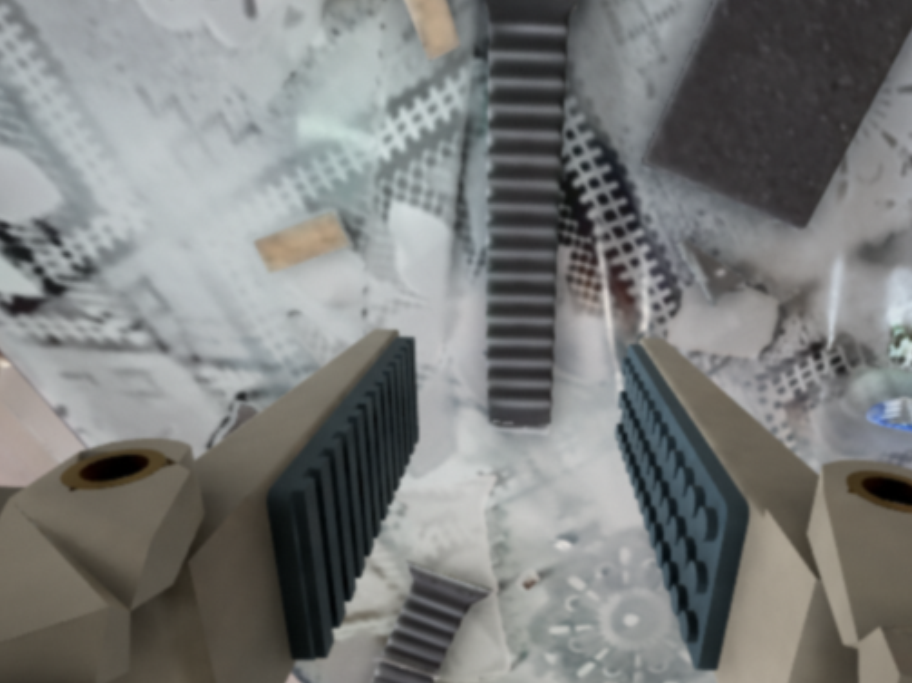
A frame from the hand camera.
Q1. How far should you strafe to line up with the short tape strip at (289, 243) (centimetres)? Count right as positive.
A1. -7.7

Q2. In the camera's picture, would you move the gripper up or down to point at the short tape strip at (289, 243)?
A2. up

Q3. State whether the surface at (758, 2) appears left or right of the gripper.
A3. right

Q4. What forward distance along the tool axis separates the fingertips from the short tape strip at (289, 243) (centimetres)?
A4. 10.5

Q5. What distance along the pointing axis separates the jaws from the surface at (758, 2) (centimetres)?
A5. 11.3

